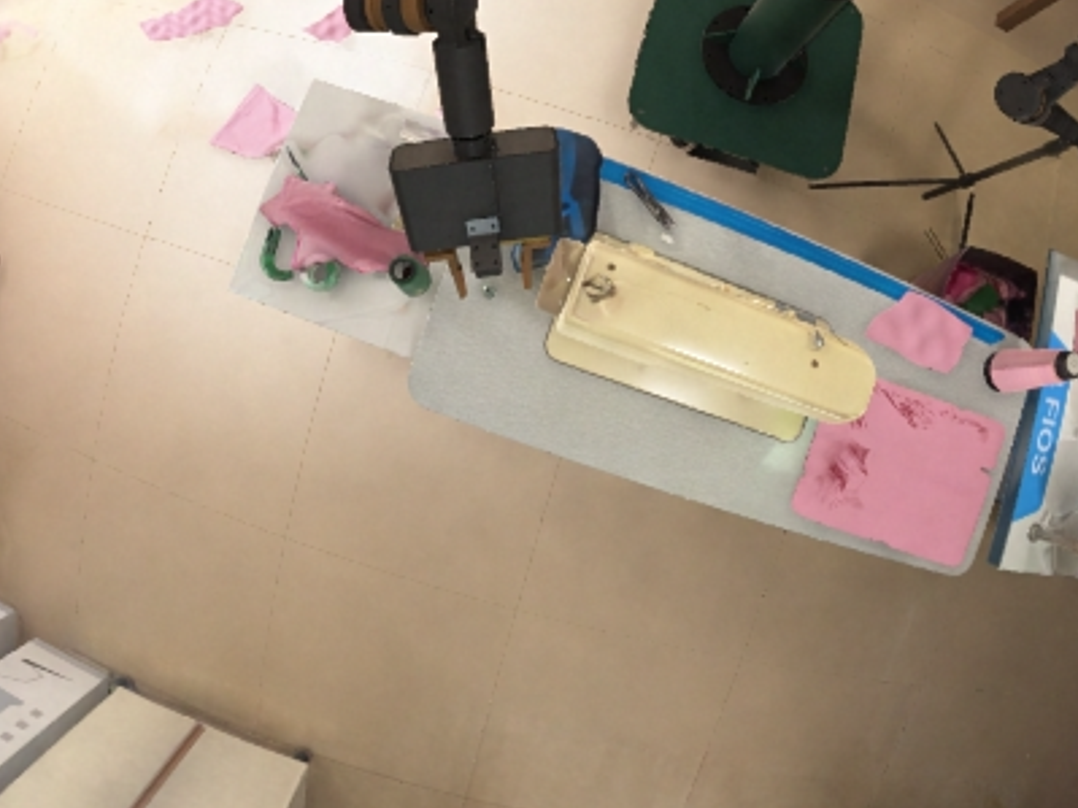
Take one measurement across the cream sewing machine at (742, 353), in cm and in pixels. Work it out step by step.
Actual size ≈ 37.7 cm
Opposite edges: (542, 283), (869, 399)
Size in pixels = √((869 − 542)² + (399 − 283)²) = 347 px
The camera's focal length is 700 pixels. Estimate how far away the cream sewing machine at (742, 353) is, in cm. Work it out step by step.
Depth = focal length × actual size / size in pixels = 700 × 37.7 / 347 = 76.1 cm
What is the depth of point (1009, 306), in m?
1.377
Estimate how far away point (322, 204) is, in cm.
87.0
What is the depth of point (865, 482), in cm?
97.7
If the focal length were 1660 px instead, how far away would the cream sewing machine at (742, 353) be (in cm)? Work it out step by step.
Depth = focal length × actual size / size in pixels = 1660 × 37.7 / 347 = 180.4 cm
